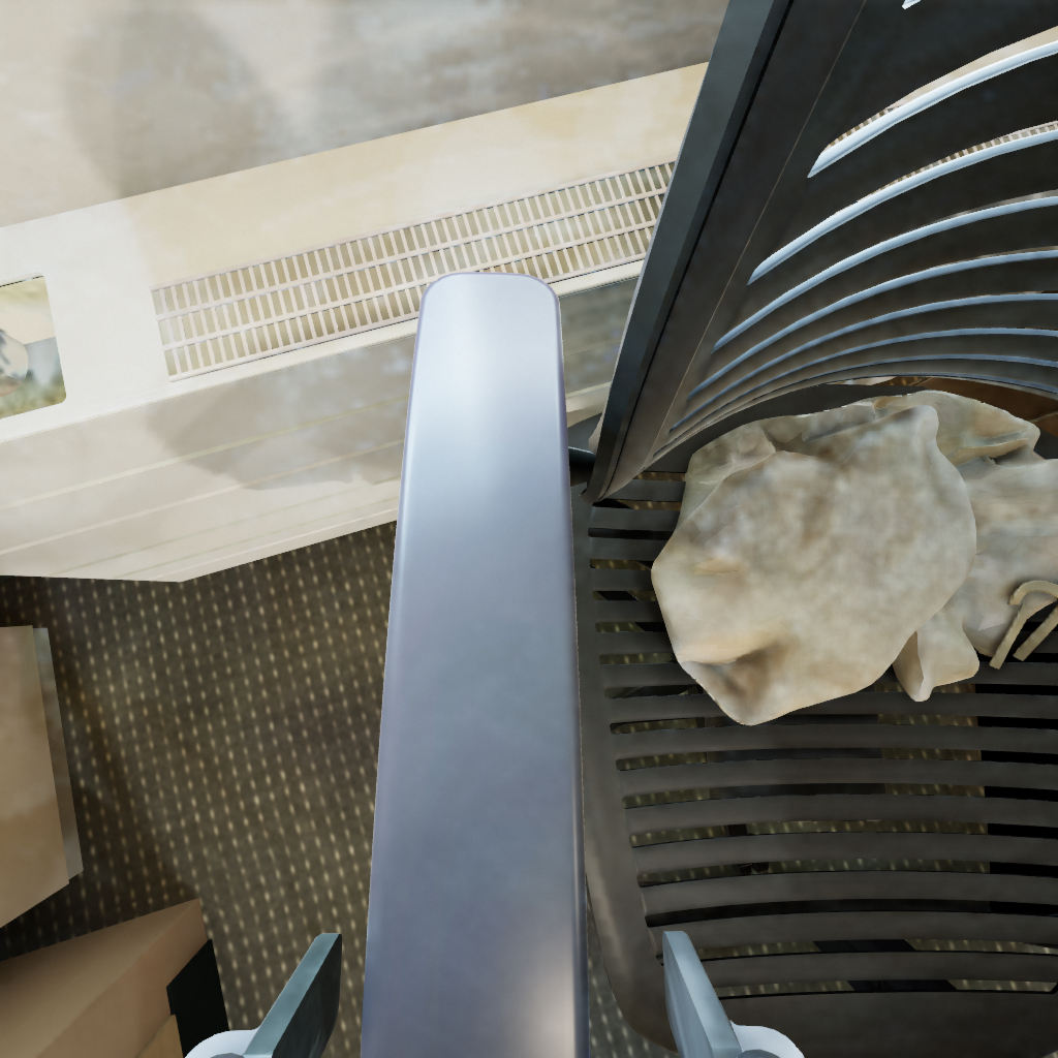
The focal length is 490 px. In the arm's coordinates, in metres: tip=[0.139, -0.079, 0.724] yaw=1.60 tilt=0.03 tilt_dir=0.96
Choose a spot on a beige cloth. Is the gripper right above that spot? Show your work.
Beige cloth: at (870, 585)
Spot straight below the gripper: (516, 656)
Offset right in the image ≈ 0.232 m
Offset up in the image ≈ 0.106 m
Image right, in the arm's axes = (cos(yaw), sin(yaw)) = (cos(1.60), sin(1.60)) = (-0.029, 1.000)
Image up, in the arm's axes = (-sin(yaw), cos(yaw)) = (-1.000, -0.029)
Move = offset right × image right + offset up × image up = 0.232 × (-0.029, 1.000) + 0.106 × (-1.000, -0.029) = (-0.113, 0.229) m
Goal = tip + move = (0.139, -0.079) + (-0.113, 0.229) = (0.026, 0.150) m
Length of the move = √((-0.113)² + 0.229²) = 0.255 m
Lined up (within 0.02 m)? 0.255 ≥ 0.02, so no
